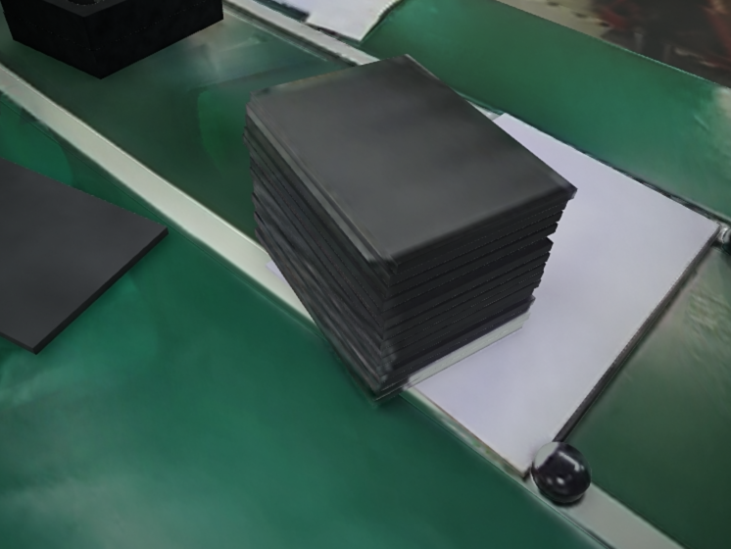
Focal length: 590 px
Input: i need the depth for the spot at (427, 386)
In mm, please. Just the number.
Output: 551
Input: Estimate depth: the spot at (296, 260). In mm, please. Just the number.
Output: 579
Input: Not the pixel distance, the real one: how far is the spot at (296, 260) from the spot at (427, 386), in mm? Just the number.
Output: 175
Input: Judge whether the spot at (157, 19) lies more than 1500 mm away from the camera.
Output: no
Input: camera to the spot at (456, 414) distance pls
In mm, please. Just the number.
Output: 533
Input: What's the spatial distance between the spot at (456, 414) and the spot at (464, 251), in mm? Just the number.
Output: 162
